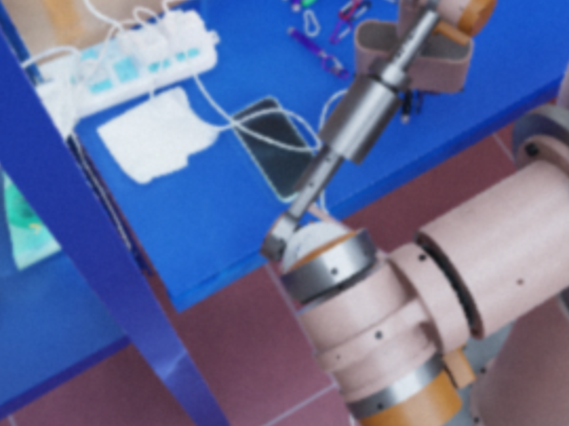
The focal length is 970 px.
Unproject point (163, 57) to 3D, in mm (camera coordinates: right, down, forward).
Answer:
(-167, -214, 1335)

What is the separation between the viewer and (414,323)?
0.69 meters

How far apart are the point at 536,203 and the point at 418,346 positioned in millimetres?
135

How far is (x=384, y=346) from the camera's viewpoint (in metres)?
0.69

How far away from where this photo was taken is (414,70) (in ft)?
3.96

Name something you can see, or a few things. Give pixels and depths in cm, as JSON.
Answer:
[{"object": "white sheet", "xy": [148, 142], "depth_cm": 134.6}, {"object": "white power strip", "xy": [108, 93], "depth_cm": 134.8}]

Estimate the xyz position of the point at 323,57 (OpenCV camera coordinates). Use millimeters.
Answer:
(56, -222, 1373)

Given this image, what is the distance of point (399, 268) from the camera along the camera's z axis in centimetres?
70.6

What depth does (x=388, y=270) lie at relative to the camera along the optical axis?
2.330 feet

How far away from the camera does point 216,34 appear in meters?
1.40

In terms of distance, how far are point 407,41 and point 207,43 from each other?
40.5cm

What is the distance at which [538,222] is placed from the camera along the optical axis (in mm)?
700

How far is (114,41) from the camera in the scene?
138.0 cm
